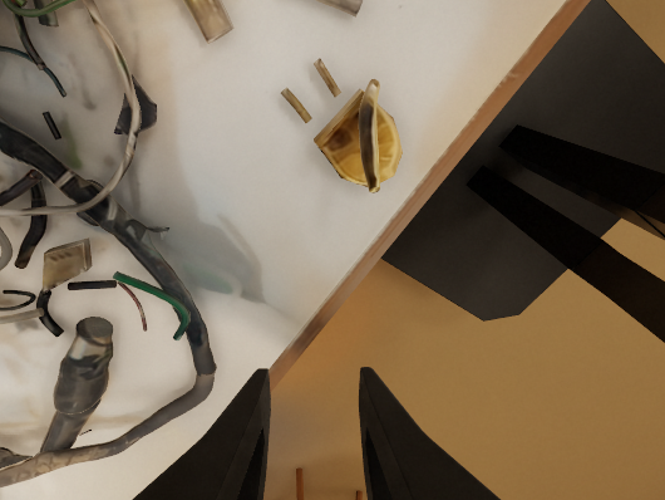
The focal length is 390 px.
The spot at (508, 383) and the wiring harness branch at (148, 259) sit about 150.0 cm from each other.
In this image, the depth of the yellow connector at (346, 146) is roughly 18.4 cm.
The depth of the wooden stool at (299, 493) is 148.3 cm.
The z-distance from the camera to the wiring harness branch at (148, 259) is 20.2 cm.
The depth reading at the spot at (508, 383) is 142.5 cm.
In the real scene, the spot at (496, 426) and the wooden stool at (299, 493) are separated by 79.2 cm, point to point.
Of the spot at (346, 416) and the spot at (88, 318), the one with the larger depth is the spot at (346, 416).
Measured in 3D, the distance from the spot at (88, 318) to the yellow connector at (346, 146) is 17.8 cm.
